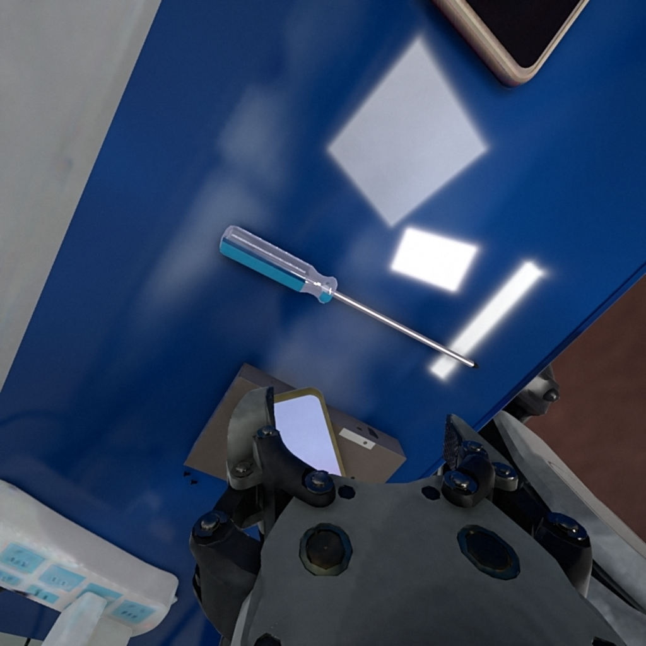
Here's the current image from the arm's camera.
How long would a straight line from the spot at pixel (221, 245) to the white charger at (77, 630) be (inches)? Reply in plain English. Between the spot at pixel (221, 245) and the white charger at (77, 630), the distance is 15.1 inches.
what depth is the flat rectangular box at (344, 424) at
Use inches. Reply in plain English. The picture puts the flat rectangular box at (344, 424) at a depth of 9.3 inches.
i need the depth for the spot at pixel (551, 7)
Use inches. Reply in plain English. Measured from the camera, the spot at pixel (551, 7) is 6.2 inches away.
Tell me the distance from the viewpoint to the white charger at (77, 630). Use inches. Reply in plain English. Judging by eye, the white charger at (77, 630) is 9.7 inches from the camera.
